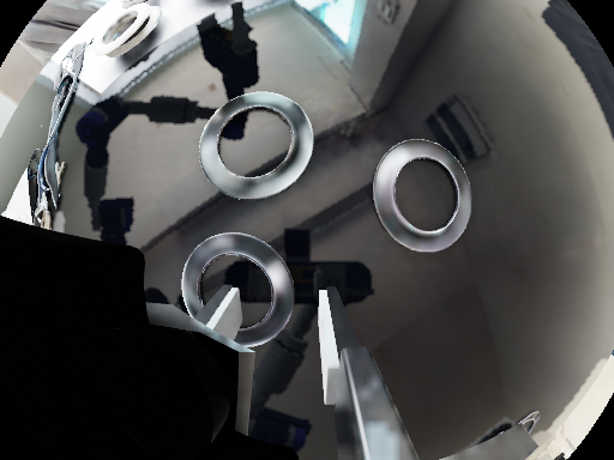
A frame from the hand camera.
The z-distance from the camera to the keys seen at (53, 170) is 126 millimeters.
The photo places the white ring seen at (137, 24) at a depth of 109 millimeters.
From the viewpoint of this photo, point (437, 151) is 123 millimeters away.
Seen from the camera, point (203, 227) lies at a depth of 126 millimeters.
The depth of point (339, 242) is 125 millimeters.
From the lens, point (402, 82) is about 125 millimeters away.
The keys seen at (53, 170) and the white ring seen at (137, 24) sit about 150 millimeters from each other.
